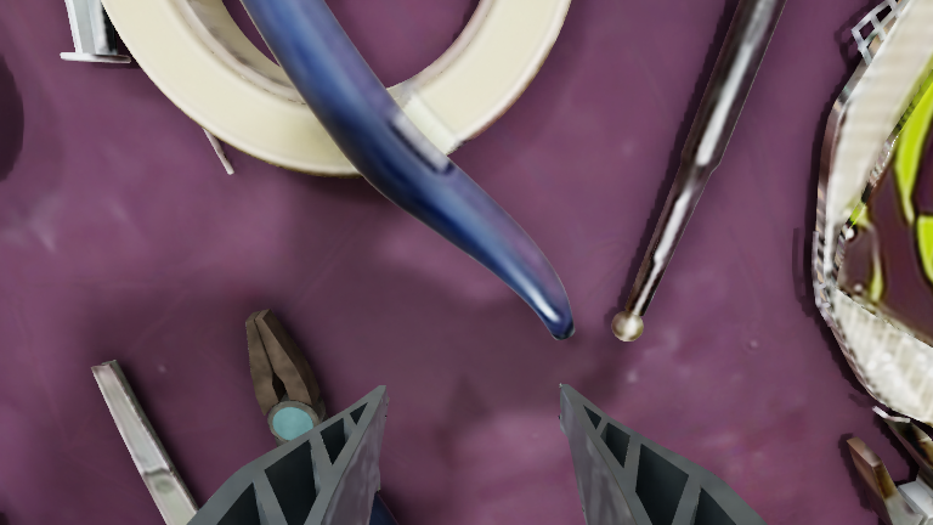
1. Report the horizontal and vertical correction that brings the gripper in line with the narrow off-white strip @ (x=148, y=466). Answer in a sentence.
Depth aside, aligning with the narrow off-white strip @ (x=148, y=466) needs a move of 11.1 centimetres to the left and 5.5 centimetres down.
2. gripper pushed 3 centimetres where it points... still short of the narrow off-white strip @ (x=148, y=466)?
yep
3. How far is it, along the gripper's heading, from the fingertips to the point at (x=452, y=306)? Answer in a sentence.
Along the gripper's pointing direction, the point at (x=452, y=306) lies ahead of the fingertips by 5.6 centimetres.
4. Can you see if the blue handled pliers @ (x=300, y=406) is left of the fingertips?
yep
5. In the wrist camera image, what side-to-side and up-down translation aligns the tool tip with the point at (x=452, y=306)? Answer in a sentence.
The in-plane displacement between the gripper axis and the point at (x=452, y=306) amounts to 0.6 centimetres to the left and 0.1 centimetres up.
6. To aim at the point at (x=747, y=181), where should the TCP go, across and up or down? Answer in a sentence.
Before approaching the point at (x=747, y=181), the arm must first move 8.1 centimetres to the right and 4.2 centimetres up.
